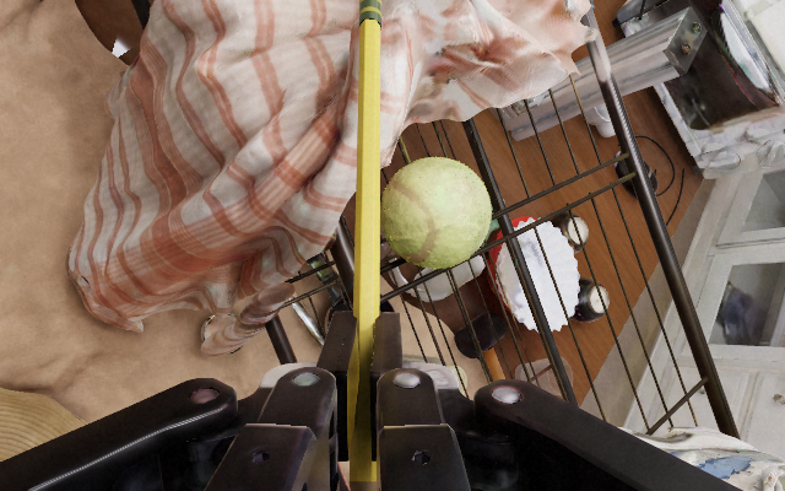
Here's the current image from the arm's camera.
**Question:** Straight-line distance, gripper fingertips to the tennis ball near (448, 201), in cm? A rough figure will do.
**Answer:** 15

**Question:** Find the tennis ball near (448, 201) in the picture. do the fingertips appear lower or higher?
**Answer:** lower

